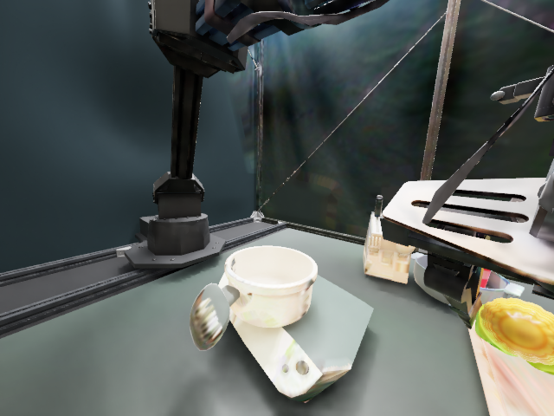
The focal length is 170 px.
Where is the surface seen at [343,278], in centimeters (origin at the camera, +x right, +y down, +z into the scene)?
(14.0, 14.9, 36.8)

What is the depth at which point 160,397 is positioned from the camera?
6.44 inches

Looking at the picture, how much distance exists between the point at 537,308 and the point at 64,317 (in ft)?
1.64

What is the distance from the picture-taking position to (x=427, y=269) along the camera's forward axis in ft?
0.38

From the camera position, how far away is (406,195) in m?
0.12

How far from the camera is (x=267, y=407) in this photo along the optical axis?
158 mm

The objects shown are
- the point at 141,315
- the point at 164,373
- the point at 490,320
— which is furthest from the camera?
the point at 141,315

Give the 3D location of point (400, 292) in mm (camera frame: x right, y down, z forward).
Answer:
(232, 158, 328)

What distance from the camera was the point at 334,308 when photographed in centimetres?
23.7

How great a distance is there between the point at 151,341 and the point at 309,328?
19.7 cm

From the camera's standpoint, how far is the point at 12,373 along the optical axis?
0.18m

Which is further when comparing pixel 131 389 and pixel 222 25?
pixel 131 389

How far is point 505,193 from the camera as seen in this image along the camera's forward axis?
94 millimetres

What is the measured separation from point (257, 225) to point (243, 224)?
2.43 inches

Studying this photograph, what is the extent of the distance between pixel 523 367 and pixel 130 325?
48.3cm

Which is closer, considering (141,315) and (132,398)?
(132,398)

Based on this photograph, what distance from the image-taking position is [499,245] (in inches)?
3.04
